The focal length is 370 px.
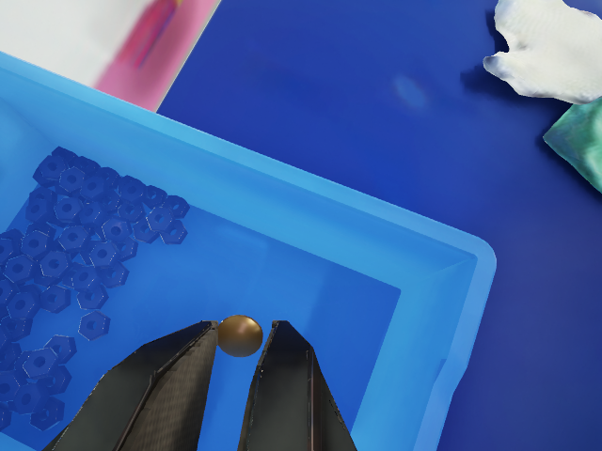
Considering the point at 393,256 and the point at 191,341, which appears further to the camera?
the point at 393,256

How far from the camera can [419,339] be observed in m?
0.084

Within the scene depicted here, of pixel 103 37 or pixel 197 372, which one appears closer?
pixel 197 372

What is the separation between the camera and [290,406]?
4.5 centimetres

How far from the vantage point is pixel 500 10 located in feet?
0.477

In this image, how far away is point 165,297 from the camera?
0.115m

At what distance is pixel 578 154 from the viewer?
0.128 metres

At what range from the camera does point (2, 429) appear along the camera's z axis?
0.338 feet

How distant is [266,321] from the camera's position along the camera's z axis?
11.3 centimetres

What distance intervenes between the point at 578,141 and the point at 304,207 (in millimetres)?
109

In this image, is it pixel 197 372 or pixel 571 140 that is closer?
pixel 197 372

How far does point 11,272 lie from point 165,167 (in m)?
0.057

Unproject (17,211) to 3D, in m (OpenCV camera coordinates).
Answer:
(-0.093, -0.004, 0.122)

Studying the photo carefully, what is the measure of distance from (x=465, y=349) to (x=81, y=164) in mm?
125

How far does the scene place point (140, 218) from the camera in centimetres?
12.0

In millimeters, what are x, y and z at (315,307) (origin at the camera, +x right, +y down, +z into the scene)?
(4, 25, 115)

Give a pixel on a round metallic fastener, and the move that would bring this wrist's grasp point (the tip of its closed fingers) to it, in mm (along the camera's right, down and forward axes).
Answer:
(236, 327), offset (0, -2, -2)

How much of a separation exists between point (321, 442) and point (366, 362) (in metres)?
0.067
